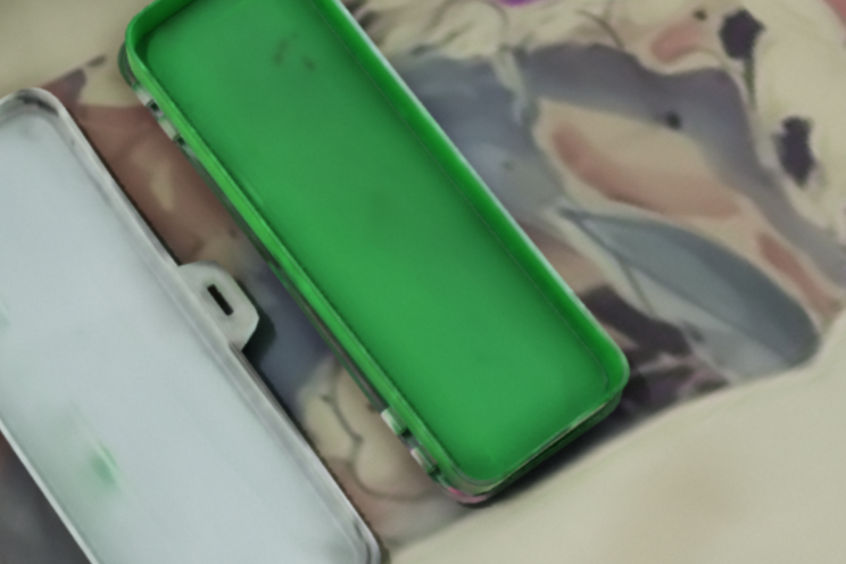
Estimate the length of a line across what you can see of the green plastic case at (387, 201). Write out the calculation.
True size ~ 7.4 cm
Endpoints: (284, 285), (455, 147)
Apparent size = sqrt((455 - 284)**2 + (285 - 147)**2) = 220 px
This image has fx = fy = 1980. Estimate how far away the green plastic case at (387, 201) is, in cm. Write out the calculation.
Distance from the camera = focal length * true size / apparent size = 1980 * 7.4 / 220 = 66.6 cm
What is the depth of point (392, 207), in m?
0.673
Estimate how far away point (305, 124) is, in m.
0.682
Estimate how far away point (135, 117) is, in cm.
69.3
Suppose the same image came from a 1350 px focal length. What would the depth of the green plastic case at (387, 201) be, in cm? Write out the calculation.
Distance from the camera = focal length * true size / apparent size = 1350 * 7.4 / 220 = 45.4 cm
